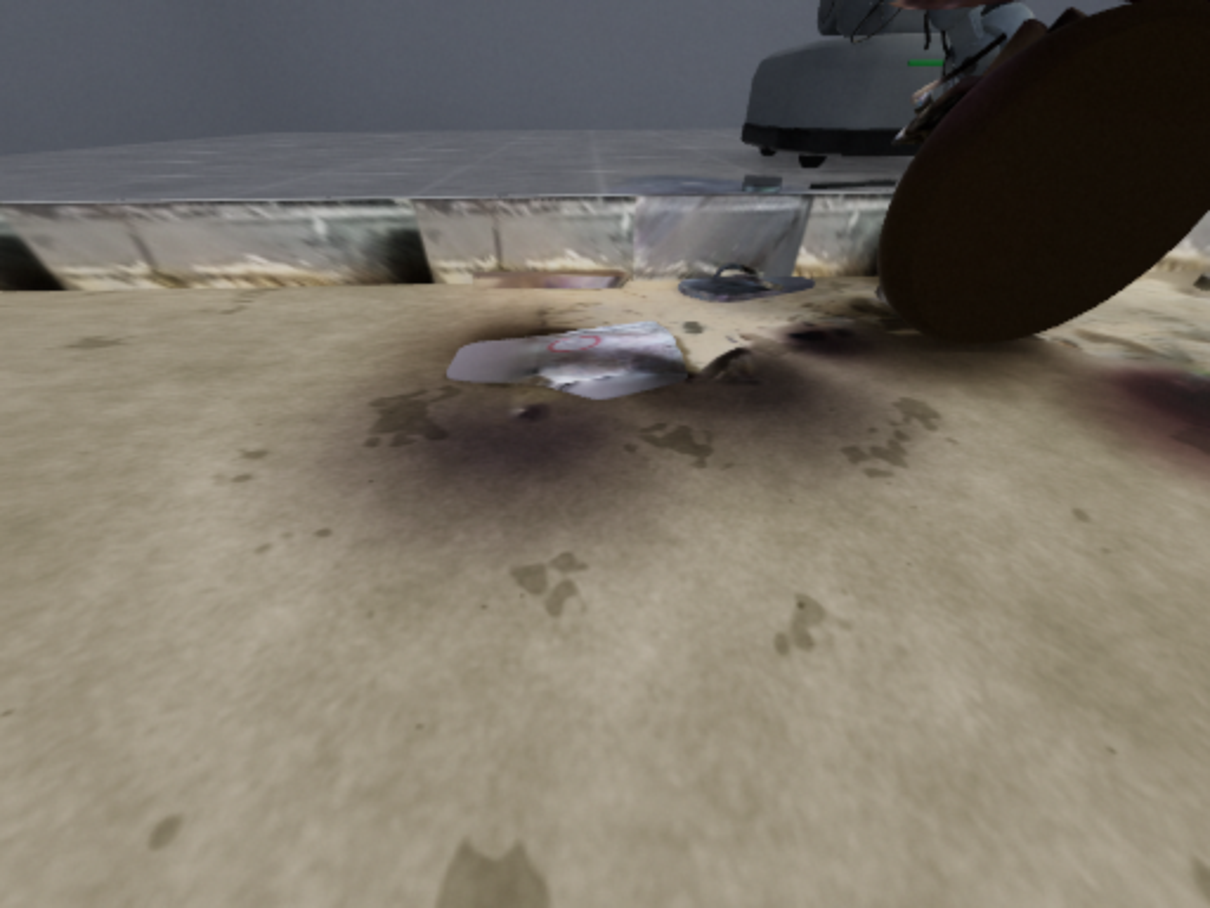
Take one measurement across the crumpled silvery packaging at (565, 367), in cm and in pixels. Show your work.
Real size ~ 32.7 cm
Edges: (463, 380), (680, 353)
Size in pixels = sqrt((680 - 463)**2 + (380 - 353)**2) = 219 px
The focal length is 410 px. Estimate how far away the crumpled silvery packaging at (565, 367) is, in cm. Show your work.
Distance from the camera = focal length * real size / size in pixels = 410 * 32.7 / 219 = 61.2 cm
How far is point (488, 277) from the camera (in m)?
0.888
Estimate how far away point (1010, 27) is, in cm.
64.4
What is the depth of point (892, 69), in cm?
92.2
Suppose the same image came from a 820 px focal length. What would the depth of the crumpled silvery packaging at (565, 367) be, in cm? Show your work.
Distance from the camera = focal length * real size / size in pixels = 820 * 32.7 / 219 = 122.4 cm
